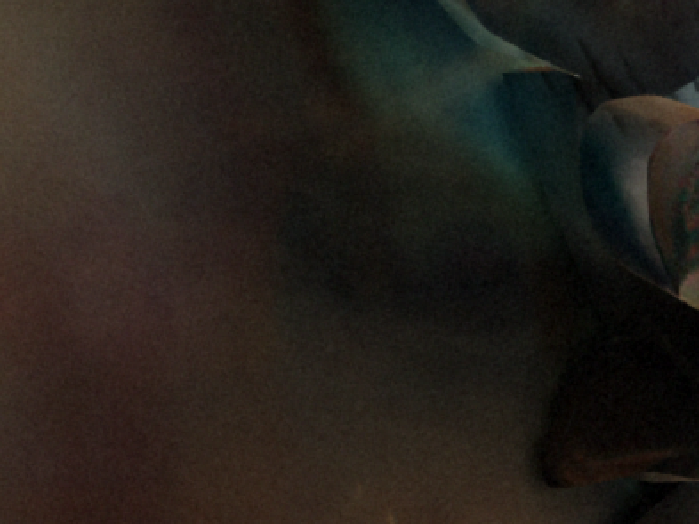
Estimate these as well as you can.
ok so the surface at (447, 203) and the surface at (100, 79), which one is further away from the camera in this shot surface at (447, 203)
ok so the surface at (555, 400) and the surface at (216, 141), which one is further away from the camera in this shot surface at (555, 400)
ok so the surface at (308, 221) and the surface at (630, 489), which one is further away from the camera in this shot surface at (630, 489)
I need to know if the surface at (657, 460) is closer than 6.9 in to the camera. No.
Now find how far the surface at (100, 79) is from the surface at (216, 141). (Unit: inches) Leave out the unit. 1.1
